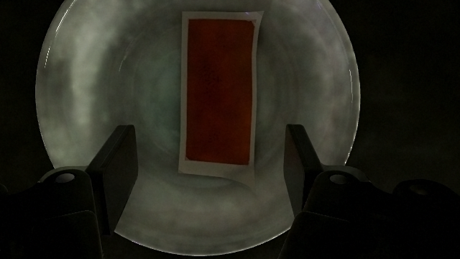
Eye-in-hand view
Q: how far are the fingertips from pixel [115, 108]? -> 5.9 centimetres
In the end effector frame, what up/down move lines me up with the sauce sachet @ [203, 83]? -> up by 1.4 centimetres
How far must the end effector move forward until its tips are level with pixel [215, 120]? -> 3.3 centimetres
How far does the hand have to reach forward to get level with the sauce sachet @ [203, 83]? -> 3.7 centimetres
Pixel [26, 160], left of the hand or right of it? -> left
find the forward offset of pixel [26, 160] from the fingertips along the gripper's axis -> 4.0 centimetres
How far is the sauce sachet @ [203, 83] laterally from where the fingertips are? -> left by 0.5 centimetres
